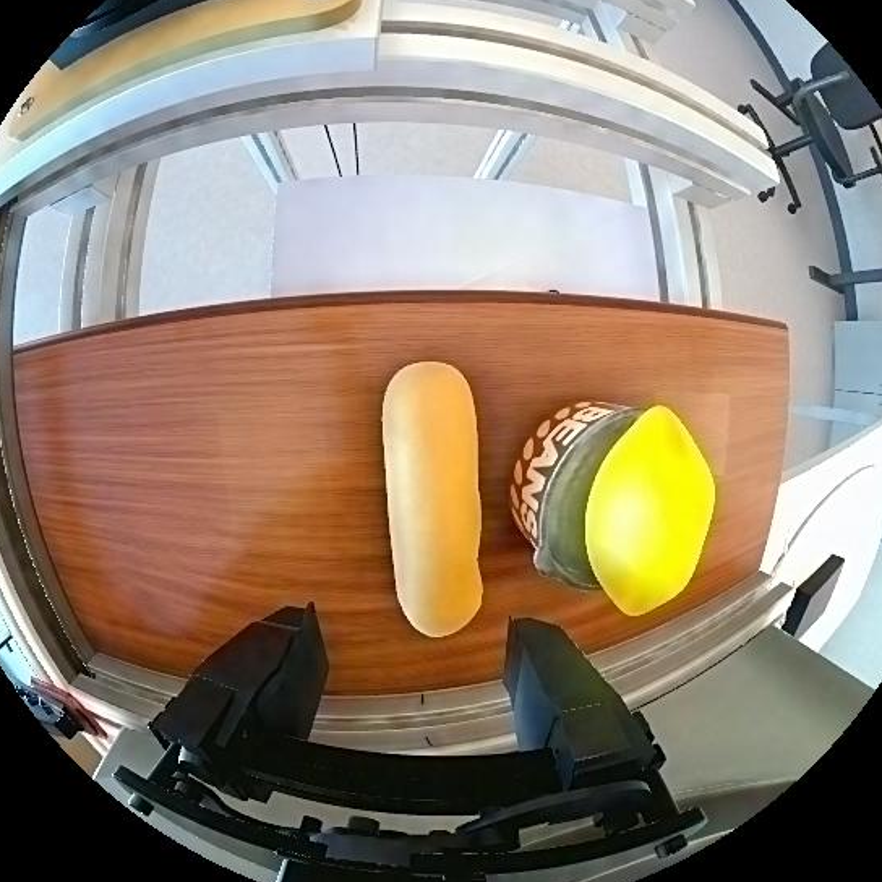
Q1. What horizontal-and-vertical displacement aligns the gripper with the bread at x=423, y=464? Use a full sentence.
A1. Before approaching the bread at x=423, y=464, the arm must first move 2 mm right and 49 mm up.

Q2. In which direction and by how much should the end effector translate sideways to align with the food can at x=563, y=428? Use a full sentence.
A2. Compared with the fingertips, the food can at x=563, y=428 sits off to the side by 46 mm right.

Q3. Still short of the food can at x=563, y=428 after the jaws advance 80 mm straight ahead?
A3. No.

